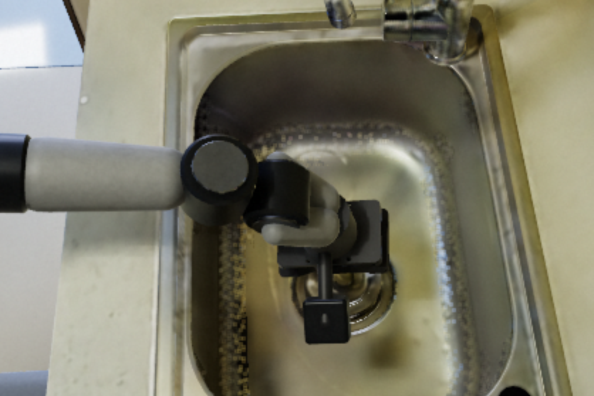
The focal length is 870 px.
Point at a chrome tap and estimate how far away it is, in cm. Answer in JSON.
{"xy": [446, 7], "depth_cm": 85.6}
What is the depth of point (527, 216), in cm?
83.3
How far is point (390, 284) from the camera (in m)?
1.006
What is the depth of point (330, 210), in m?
0.798
